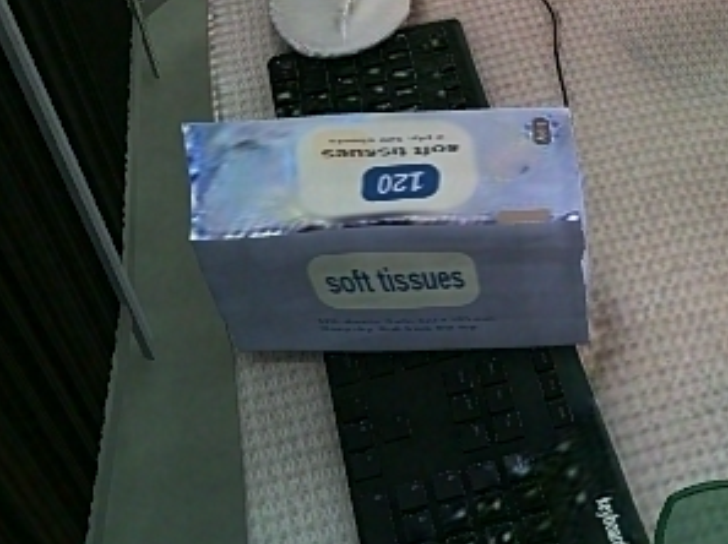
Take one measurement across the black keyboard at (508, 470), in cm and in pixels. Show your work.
Actual size ≈ 14.3 cm
Edge pixels: (350, 502), (615, 449)
Size in pixels = √((615 - 350)² + (502 - 449)²) = 270 px
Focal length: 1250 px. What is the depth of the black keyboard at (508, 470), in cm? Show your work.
Distance = focal length × actual size / size in pixels = 1250 × 14.3 / 270 = 66.2 cm
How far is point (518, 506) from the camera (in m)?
0.654
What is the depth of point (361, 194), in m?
0.659
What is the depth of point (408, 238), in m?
0.644
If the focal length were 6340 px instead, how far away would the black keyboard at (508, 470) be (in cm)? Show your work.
Distance = focal length × actual size / size in pixels = 6340 × 14.3 / 270 = 335.8 cm
